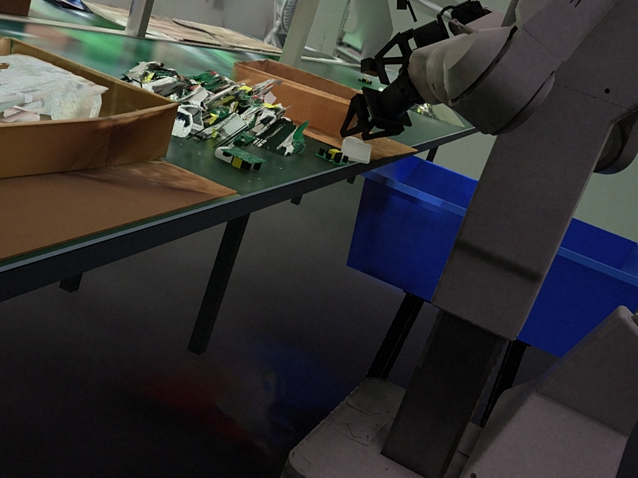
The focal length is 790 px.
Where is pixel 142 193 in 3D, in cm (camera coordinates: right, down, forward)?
(-17.2, -4.5, 76.9)

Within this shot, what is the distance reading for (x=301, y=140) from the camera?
125.6cm

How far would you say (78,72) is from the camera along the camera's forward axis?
0.944 m

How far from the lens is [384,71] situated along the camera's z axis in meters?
1.445

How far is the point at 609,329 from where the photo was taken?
1.293m

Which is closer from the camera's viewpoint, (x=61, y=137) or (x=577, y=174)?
(x=61, y=137)

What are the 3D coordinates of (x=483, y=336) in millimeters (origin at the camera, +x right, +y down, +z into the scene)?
(283, 168, 1356)

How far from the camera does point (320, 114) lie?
4.946 feet

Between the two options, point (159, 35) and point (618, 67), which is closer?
point (618, 67)

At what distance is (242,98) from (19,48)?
1.153 feet

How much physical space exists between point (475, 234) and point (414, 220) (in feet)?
1.097

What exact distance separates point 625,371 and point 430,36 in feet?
2.683

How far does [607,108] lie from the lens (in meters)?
1.201

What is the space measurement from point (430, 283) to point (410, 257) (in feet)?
0.227

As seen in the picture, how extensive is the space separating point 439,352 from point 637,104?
0.525 meters

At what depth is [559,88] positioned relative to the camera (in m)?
1.222

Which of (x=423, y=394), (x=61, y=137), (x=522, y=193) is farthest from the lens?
(x=423, y=394)

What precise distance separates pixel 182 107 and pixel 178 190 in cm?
30.6

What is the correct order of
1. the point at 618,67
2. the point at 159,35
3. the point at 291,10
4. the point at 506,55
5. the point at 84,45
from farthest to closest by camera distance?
the point at 291,10 > the point at 159,35 > the point at 84,45 > the point at 618,67 > the point at 506,55

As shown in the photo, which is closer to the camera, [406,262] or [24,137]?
[24,137]

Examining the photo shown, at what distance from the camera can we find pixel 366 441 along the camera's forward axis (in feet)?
4.857

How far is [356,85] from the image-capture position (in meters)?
2.883

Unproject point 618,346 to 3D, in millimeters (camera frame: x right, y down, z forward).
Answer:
(491, 176, 1291)
